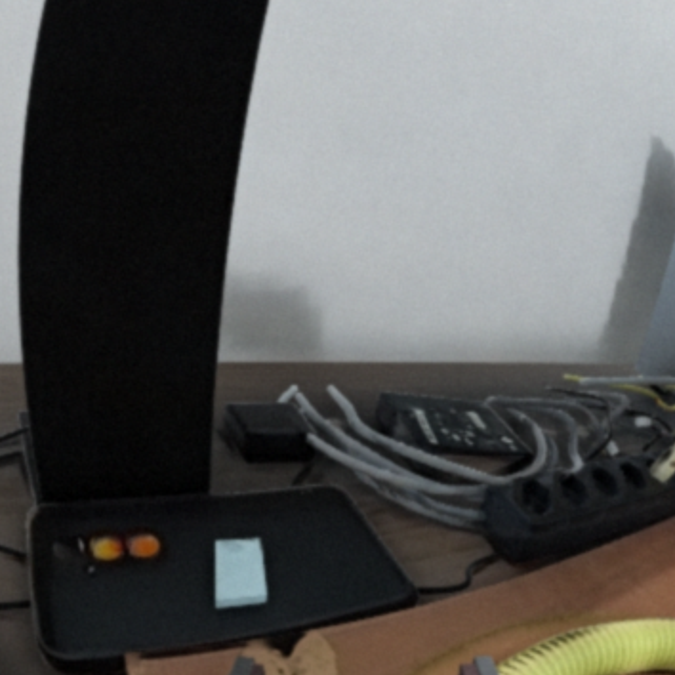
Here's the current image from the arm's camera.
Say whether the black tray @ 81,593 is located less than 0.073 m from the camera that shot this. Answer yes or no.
no
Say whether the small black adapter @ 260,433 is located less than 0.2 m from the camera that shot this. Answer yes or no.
no
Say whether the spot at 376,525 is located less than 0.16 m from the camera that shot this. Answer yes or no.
no
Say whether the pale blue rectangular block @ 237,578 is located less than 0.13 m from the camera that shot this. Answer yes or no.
no
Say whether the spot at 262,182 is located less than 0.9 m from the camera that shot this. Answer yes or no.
yes
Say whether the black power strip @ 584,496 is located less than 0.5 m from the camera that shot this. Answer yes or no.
yes
